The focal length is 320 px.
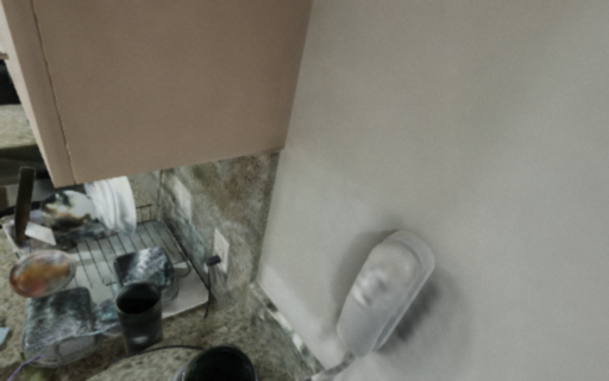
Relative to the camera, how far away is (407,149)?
0.376 m

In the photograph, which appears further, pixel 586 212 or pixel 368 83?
pixel 368 83

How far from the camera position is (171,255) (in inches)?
40.55

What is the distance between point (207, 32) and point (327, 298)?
17.42 inches

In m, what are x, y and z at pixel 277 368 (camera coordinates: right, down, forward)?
(-0.059, 0.391, 0.708)

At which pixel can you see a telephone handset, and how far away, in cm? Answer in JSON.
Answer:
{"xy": [380, 293], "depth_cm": 38.0}

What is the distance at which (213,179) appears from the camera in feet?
2.473

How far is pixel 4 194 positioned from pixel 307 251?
1.467 meters

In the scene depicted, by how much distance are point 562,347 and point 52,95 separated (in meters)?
0.539

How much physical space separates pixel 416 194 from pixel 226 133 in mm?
270

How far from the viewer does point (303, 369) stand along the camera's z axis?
2.113 ft

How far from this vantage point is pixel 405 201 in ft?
1.298

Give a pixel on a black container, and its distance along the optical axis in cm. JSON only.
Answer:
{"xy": [144, 318], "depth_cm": 64.8}

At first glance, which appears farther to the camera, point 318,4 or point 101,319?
point 101,319

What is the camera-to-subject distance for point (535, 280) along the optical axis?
1.006 ft

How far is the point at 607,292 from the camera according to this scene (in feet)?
0.880

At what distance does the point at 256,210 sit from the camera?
2.092 feet

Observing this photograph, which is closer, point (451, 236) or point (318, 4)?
point (451, 236)

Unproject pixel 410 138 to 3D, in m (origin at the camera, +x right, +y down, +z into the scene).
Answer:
(0.122, -0.059, 0.369)
